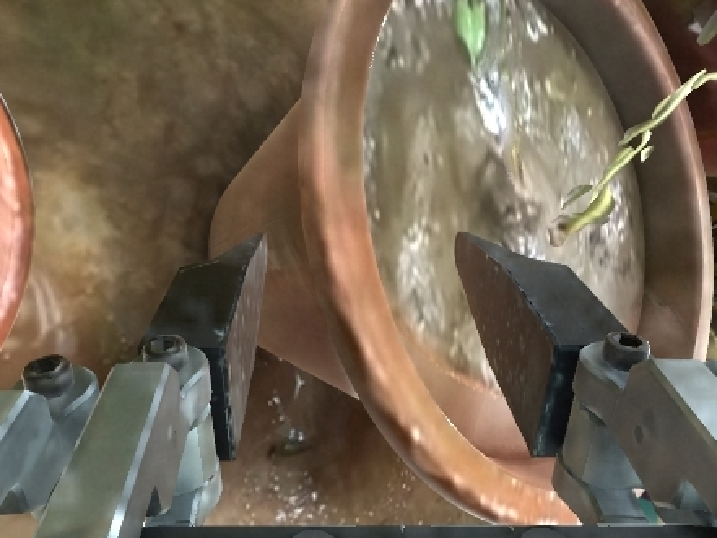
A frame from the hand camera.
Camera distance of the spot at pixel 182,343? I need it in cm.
7 centimeters.
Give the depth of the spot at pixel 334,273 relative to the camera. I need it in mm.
166 millimeters.
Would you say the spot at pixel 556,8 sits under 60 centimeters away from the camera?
Yes.
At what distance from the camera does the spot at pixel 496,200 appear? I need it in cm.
25 centimeters.
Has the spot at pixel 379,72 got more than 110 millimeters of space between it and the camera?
Yes.
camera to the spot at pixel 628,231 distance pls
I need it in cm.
33 centimeters.
